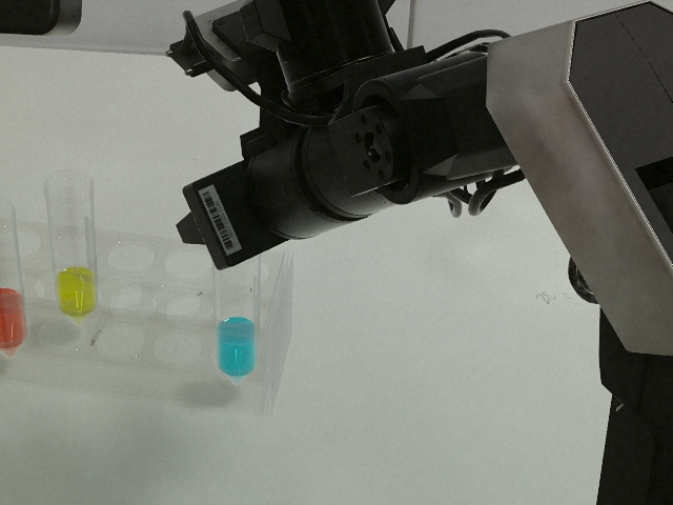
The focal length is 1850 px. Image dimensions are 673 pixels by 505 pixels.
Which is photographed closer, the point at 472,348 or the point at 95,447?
the point at 95,447

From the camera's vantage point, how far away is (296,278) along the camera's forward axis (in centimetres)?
126.8

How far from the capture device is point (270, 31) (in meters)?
0.907

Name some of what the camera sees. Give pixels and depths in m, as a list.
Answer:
- test tube [62, 202]: 1.131 m

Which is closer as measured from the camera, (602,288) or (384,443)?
(602,288)

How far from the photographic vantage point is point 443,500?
1.114 metres

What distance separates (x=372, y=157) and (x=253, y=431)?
0.347 meters

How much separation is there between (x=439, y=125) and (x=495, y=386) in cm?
41.3

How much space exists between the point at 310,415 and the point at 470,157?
0.401m

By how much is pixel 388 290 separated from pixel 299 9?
387 millimetres

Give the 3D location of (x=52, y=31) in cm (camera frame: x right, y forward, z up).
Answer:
(-10.2, 66.2, 7.9)

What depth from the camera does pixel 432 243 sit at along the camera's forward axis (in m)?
1.302

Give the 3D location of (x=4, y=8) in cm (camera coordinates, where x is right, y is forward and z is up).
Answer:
(-11.7, 65.6, 8.6)

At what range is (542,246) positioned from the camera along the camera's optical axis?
4.275 feet

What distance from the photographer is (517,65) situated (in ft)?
2.402

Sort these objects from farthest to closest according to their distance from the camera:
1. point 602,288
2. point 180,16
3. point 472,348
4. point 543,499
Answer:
point 180,16, point 472,348, point 543,499, point 602,288

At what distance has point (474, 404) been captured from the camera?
1.178 meters

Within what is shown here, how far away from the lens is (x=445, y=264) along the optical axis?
128.5cm
